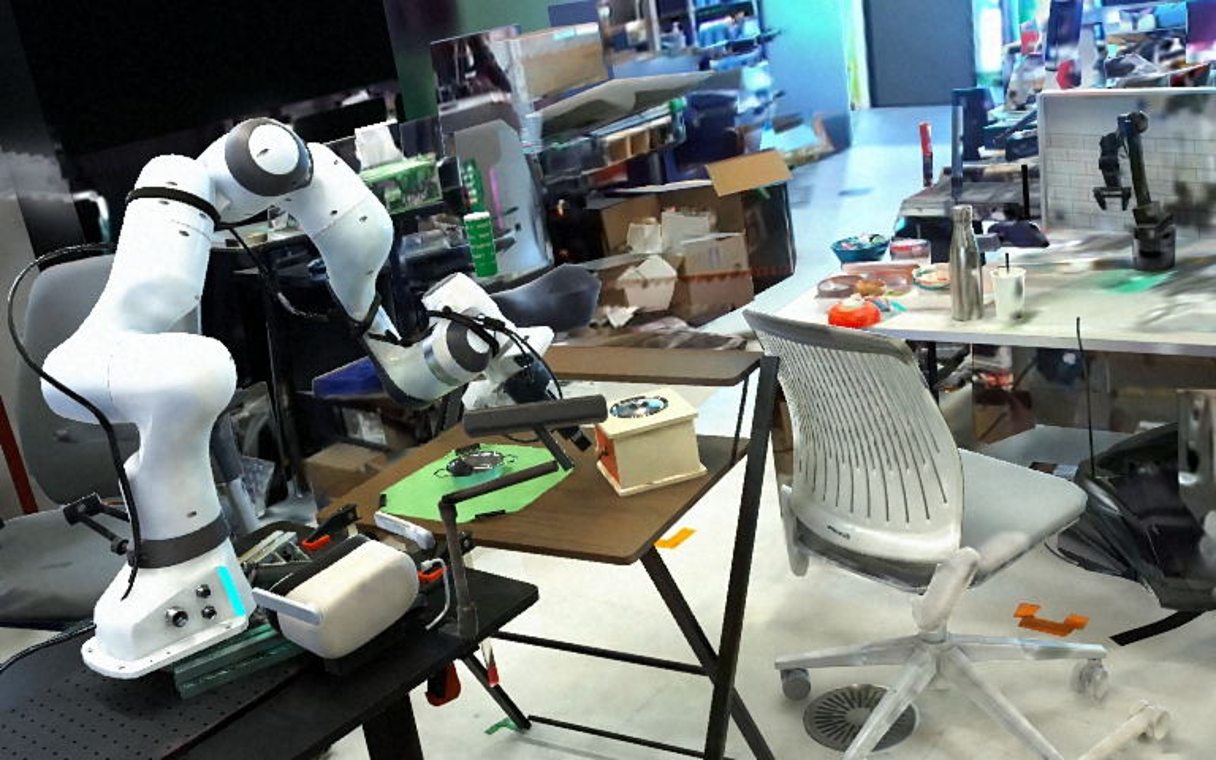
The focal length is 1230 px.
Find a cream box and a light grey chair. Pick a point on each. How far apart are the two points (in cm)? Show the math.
Cream box: at (656, 448), depth: about 197.9 cm
Light grey chair: at (855, 428), depth: about 210.2 cm
Difference across the image: about 34.6 cm
Depth difference = 210.2 - 197.9 = 12.3 cm
Straight-line distance = sqrt(difference across the image^2 + depth difference^2) = sqrt(34.6^2 + 12.3^2) = 36.7 cm
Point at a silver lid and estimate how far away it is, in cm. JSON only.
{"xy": [648, 402], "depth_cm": 204.2}
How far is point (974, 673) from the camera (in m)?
2.304
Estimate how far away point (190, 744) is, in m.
1.453
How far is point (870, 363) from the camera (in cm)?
197.2
